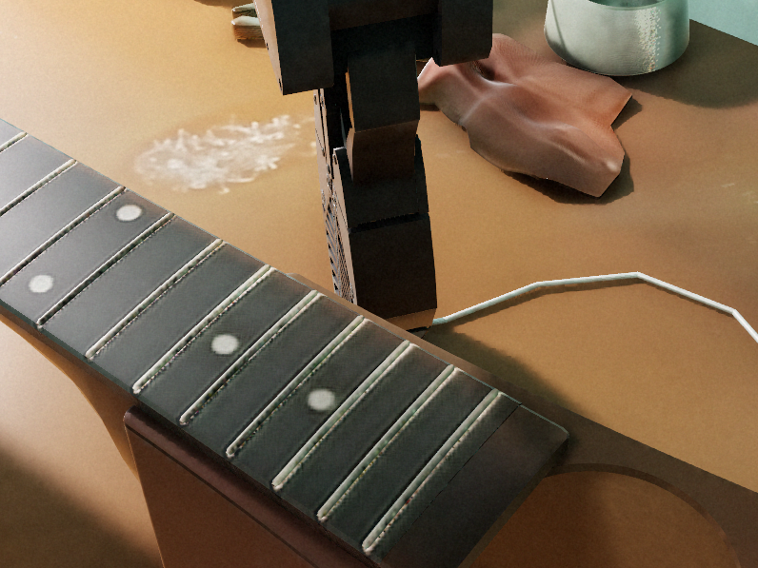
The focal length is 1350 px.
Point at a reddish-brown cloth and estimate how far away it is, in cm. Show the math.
Position in the image: (504, 94)
Opposite edges: (422, 69), (623, 150)
Size in pixels = sqrt((623 - 422)^2 + (150 - 69)^2) = 217 px
Physical size ≈ 8.9 cm
Distance = focal length * physical size / size in pixels = 1350 * 8.9 / 217 = 55.4 cm
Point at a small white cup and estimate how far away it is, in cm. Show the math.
Position in the image: (642, 31)
Opposite edges: (547, 5), (688, 5)
Size in pixels = 688 - 547 = 141 px
Physical size ≈ 5.8 cm
Distance = focal length * physical size / size in pixels = 1350 * 5.8 / 141 = 55.5 cm
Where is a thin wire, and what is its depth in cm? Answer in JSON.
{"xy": [729, 310], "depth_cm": 46.0}
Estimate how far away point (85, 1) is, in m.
0.623
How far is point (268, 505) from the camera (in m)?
0.304
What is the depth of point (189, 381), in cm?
32.5
